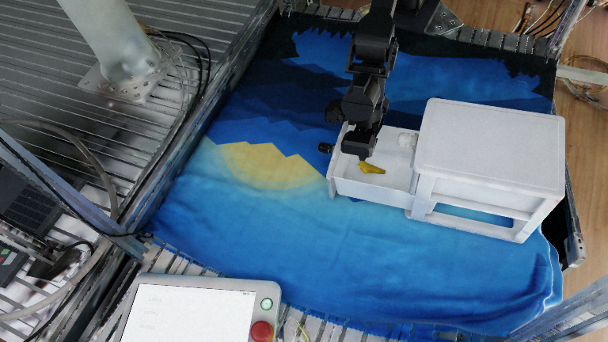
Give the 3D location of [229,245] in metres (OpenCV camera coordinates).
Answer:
(-0.163, 0.164, 0.882)

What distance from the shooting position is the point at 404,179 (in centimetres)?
90.2

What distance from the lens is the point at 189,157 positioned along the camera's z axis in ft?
3.36

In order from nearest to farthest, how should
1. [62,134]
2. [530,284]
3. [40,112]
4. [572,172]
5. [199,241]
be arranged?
[530,284] < [199,241] < [62,134] < [40,112] < [572,172]

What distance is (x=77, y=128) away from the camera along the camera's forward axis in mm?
1029

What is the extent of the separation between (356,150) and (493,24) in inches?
74.34

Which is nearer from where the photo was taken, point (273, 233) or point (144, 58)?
point (273, 233)

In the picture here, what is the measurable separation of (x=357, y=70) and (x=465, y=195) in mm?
304

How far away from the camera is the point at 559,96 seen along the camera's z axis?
1893 millimetres

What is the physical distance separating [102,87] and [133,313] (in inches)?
24.44

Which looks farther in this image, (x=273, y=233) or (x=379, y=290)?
(x=273, y=233)

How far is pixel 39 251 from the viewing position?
0.80m

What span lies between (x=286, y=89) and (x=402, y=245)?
0.54m

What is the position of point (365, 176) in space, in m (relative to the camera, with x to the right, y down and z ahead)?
(0.140, 0.014, 0.919)

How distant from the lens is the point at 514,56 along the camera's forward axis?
106.5 cm

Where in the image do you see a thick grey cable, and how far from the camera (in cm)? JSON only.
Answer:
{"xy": [115, 203], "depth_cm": 87.2}

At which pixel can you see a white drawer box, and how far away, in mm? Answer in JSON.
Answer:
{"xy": [460, 139], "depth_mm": 716}

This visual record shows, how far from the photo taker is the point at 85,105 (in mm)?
1071

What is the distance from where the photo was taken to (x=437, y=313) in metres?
0.76
